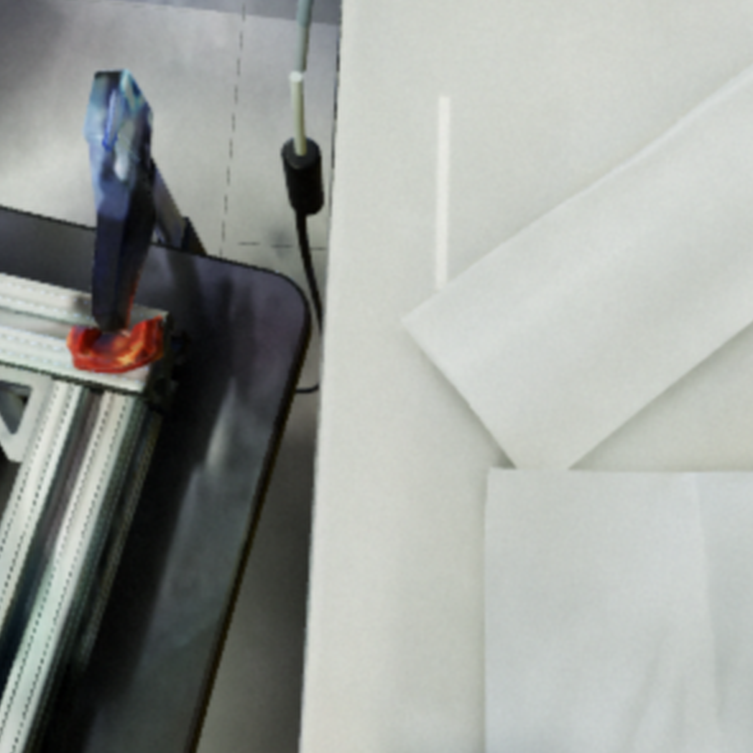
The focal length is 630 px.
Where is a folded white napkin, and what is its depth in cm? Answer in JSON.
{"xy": [703, 185], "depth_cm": 24.9}
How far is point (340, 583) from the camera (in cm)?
21.3
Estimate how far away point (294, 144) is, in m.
0.439
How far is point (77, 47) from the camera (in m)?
1.162
